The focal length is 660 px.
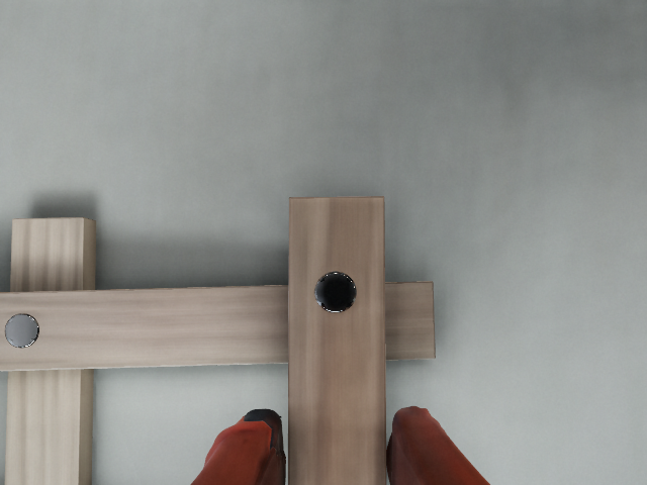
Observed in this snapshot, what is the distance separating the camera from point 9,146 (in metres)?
0.166

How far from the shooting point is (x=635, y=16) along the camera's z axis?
0.510 feet

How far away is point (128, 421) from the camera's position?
0.158m

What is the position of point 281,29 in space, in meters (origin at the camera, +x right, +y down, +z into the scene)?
(-0.010, -0.052, 0.162)

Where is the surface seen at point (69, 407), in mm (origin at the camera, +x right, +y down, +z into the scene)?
(-58, 38, 151)

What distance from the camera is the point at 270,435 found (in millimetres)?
108

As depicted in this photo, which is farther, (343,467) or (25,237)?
(25,237)

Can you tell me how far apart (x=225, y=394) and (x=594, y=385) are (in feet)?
0.279

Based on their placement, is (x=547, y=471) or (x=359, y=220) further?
(x=547, y=471)

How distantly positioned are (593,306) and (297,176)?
0.075 m

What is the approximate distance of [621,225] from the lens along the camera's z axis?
0.152m

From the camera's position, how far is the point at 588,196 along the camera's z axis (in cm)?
15.3

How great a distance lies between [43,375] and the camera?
0.153 meters

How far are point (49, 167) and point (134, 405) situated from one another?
0.063 meters

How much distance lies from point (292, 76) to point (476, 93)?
0.146 feet

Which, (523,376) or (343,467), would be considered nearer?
(343,467)

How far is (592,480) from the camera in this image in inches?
5.81

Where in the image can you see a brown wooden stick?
(347, 245)
